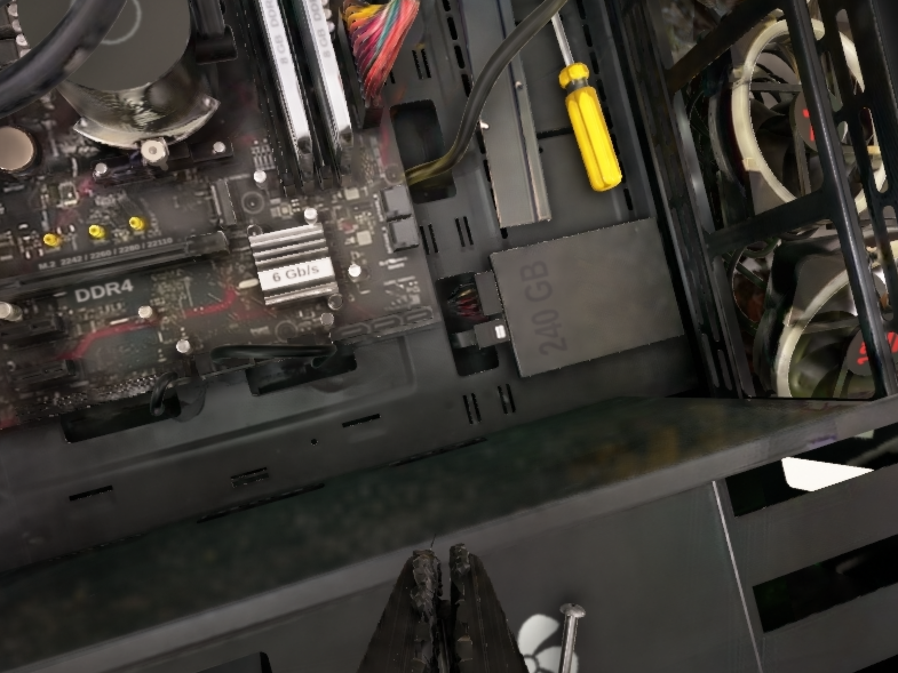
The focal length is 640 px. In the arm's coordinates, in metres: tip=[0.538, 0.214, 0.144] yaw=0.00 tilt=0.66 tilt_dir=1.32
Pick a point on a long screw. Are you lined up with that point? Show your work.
Long screw: pixel (570, 608)
Where the gripper would land, going straight down: (362, 450)
Offset right in the picture ≈ 0.044 m
Offset up in the picture ≈ -0.026 m
Picture right, in the arm's axes = (cos(yaw), sin(yaw)) = (cos(0.00), sin(0.00)) = (1.000, 0.000)
Picture up, in the arm's axes = (-sin(yaw), cos(yaw)) = (0.000, 1.000)
Move = offset right × picture right + offset up × picture up = 0.044 × (1.000, 0.000) + (-0.026) × (0.000, 1.000) = (0.044, -0.026) m
New position = tip + move = (0.538, 0.214) + (0.044, -0.026) = (0.582, 0.188) m
Length of the move = √(0.044² + (-0.026)²) = 0.051 m
Lined up (within 0.02 m)? 0.051 ≥ 0.02, so no
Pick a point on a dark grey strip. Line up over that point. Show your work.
Dark grey strip: pixel (517, 155)
Where the gripper would land, going straight down: (362, 450)
Offset right in the picture ≈ 0.084 m
Offset up in the picture ≈ 0.160 m
Picture right, in the arm's axes = (cos(yaw), sin(yaw)) = (cos(0.00), sin(0.00)) = (1.000, 0.000)
Picture up, in the arm's axes = (-sin(yaw), cos(yaw)) = (0.000, 1.000)
Move = offset right × picture right + offset up × picture up = 0.084 × (1.000, 0.000) + 0.160 × (0.000, 1.000) = (0.084, 0.160) m
New position = tip + move = (0.538, 0.214) + (0.084, 0.160) = (0.622, 0.374) m
Length of the move = √(0.084² + 0.160²) = 0.181 m
Lined up to begin with (within 0.02 m)? 0.181 ≥ 0.02, so no
